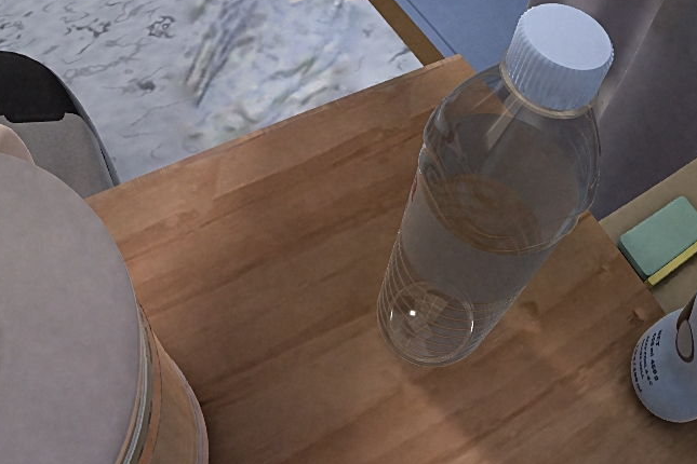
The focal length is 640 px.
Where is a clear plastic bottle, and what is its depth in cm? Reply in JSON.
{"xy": [495, 212], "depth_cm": 20.4}
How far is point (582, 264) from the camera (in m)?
0.387
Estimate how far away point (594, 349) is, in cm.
35.4
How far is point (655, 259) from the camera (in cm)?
41.4
